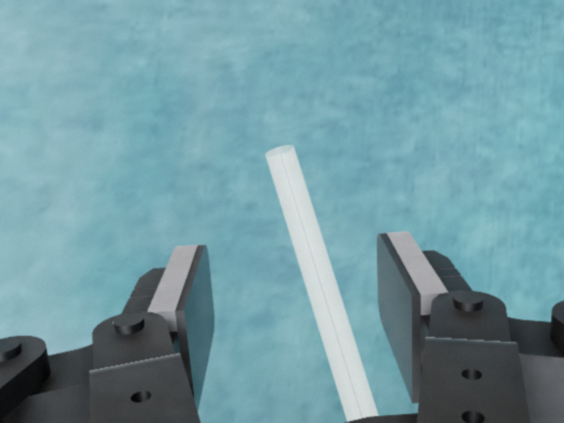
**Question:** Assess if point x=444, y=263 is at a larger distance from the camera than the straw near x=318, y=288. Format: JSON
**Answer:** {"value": false}

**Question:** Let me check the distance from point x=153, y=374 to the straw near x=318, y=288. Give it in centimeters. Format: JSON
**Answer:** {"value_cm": 15}

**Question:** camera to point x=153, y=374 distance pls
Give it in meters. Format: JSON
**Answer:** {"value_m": 0.09}

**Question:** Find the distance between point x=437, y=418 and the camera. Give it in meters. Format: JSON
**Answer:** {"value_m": 0.07}

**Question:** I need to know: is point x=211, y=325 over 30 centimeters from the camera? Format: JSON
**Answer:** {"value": false}

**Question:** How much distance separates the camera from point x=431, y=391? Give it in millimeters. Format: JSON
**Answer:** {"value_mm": 80}

